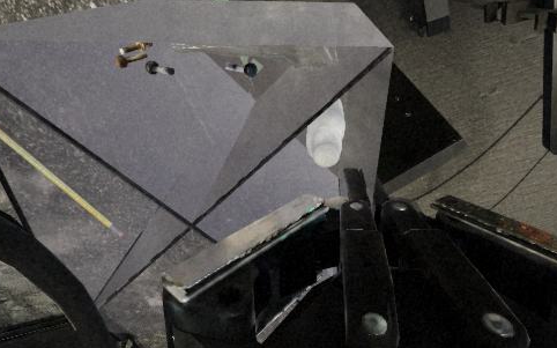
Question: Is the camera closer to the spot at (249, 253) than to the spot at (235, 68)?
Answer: Yes

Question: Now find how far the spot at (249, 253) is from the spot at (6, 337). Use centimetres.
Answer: 65.5 centimeters

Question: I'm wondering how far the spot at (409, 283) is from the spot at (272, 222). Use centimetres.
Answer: 4.3 centimeters

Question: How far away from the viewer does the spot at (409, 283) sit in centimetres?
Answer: 8.9 centimeters

